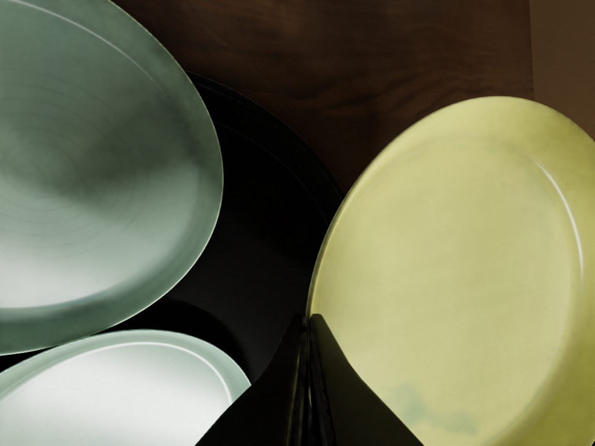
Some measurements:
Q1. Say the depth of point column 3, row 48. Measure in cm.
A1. 12.4

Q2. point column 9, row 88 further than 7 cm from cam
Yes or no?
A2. yes

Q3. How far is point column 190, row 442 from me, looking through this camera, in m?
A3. 0.185

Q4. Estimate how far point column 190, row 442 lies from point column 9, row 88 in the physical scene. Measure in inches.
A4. 9.5

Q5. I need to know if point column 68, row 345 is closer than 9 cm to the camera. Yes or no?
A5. no

